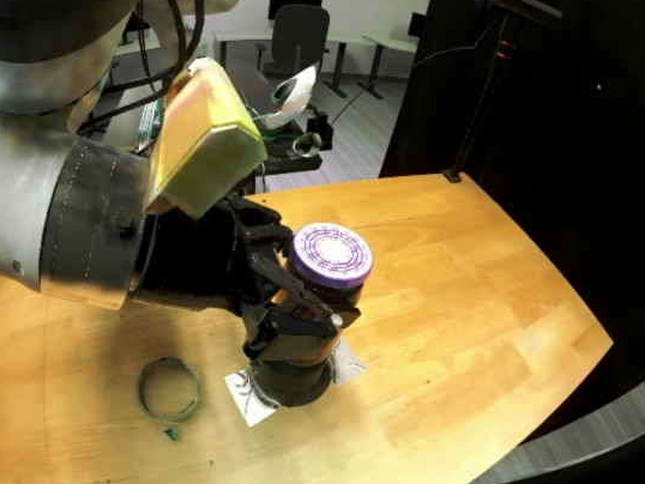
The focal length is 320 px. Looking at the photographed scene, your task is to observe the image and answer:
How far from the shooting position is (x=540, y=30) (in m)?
0.508

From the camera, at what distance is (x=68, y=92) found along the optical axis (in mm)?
118

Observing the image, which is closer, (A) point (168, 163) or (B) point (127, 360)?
(A) point (168, 163)

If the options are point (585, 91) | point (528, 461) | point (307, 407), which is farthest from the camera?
point (528, 461)

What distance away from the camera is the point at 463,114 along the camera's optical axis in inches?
31.90

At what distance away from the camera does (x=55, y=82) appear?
10.1 cm

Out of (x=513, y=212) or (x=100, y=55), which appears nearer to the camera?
(x=100, y=55)

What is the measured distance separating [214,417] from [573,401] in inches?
35.75

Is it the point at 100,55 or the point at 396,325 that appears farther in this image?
the point at 396,325

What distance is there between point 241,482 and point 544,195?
0.809m

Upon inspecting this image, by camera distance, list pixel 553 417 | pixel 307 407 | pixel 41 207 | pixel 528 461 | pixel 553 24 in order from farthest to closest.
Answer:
1. pixel 528 461
2. pixel 553 417
3. pixel 553 24
4. pixel 307 407
5. pixel 41 207

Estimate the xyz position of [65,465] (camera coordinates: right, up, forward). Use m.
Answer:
(-0.318, -0.260, 0.229)

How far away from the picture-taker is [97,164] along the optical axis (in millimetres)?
123

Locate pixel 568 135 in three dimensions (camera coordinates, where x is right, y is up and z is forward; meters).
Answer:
(0.539, 0.246, 0.535)

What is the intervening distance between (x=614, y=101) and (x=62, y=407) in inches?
41.55

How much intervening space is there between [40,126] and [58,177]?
0.149 feet

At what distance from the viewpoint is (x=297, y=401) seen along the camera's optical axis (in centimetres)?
34.6

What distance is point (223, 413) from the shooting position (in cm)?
32.6

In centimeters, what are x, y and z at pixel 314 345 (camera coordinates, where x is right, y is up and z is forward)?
(-0.5, -6.5, 19.4)

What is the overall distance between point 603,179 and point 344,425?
68.0 centimetres

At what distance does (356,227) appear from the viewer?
1.932 ft

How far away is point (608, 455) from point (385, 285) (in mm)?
745

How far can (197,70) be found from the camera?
15.7 centimetres
